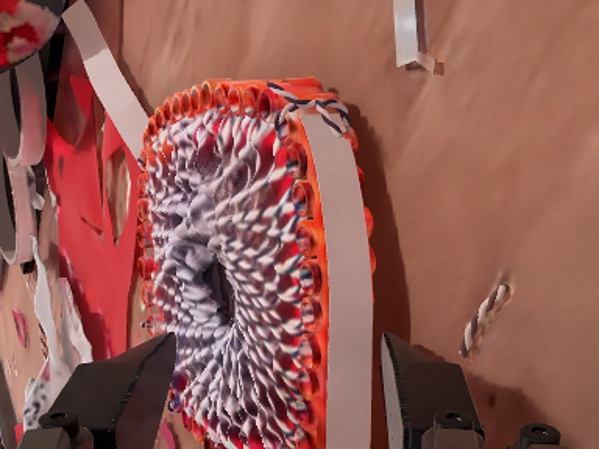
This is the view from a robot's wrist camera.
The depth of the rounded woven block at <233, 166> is 23.1 centimeters.
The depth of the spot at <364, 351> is 20.5 centimeters.
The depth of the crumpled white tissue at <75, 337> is 43.6 centimeters.
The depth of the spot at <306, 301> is 20.4 centimeters.
